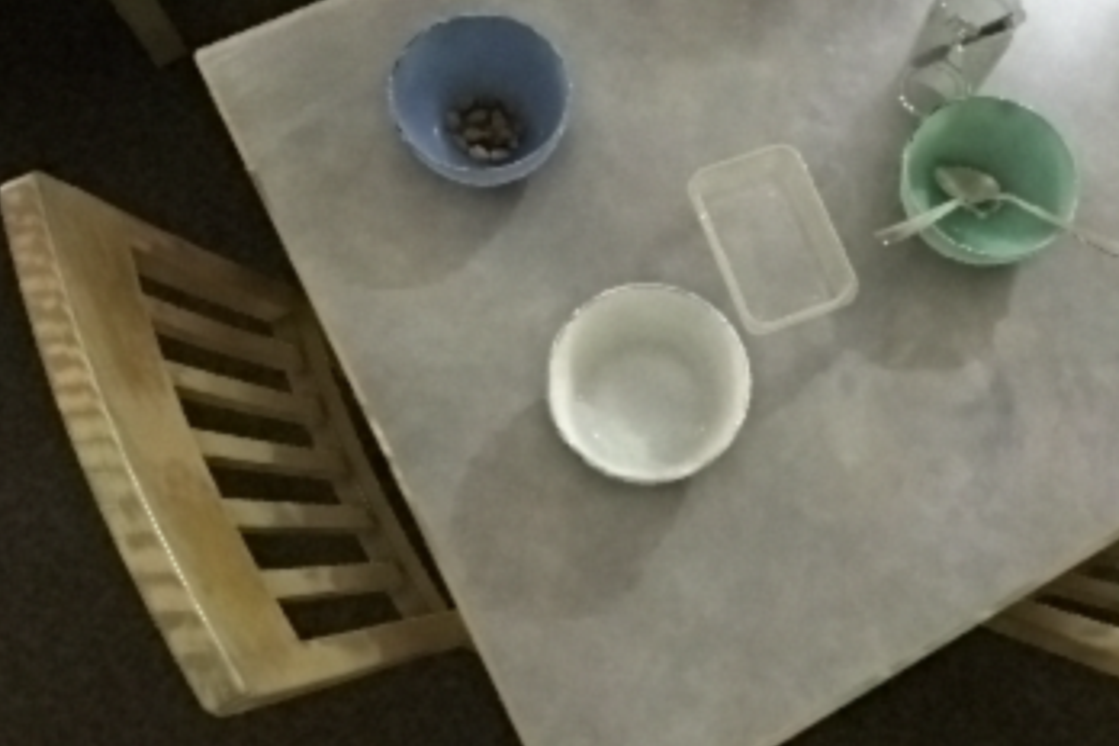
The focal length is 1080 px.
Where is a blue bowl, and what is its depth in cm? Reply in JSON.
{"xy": [422, 94], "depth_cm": 93.7}
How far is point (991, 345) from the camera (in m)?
0.932
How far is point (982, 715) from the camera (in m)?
1.564
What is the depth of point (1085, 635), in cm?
88.7
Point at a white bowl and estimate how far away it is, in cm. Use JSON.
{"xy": [651, 400], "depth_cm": 89.0}
